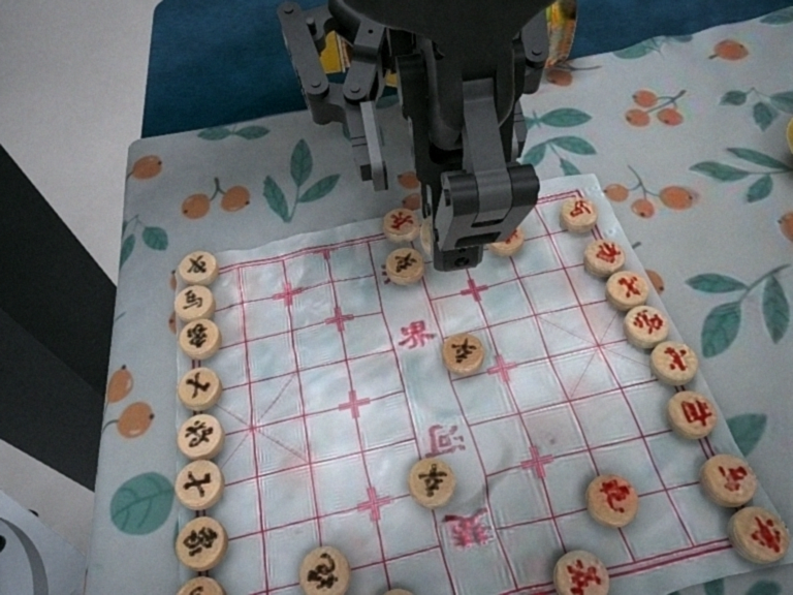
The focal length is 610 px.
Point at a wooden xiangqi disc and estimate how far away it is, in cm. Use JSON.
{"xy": [728, 480], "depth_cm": 30.1}
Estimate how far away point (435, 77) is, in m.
0.170
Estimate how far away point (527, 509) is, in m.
0.310
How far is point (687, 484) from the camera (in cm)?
31.2
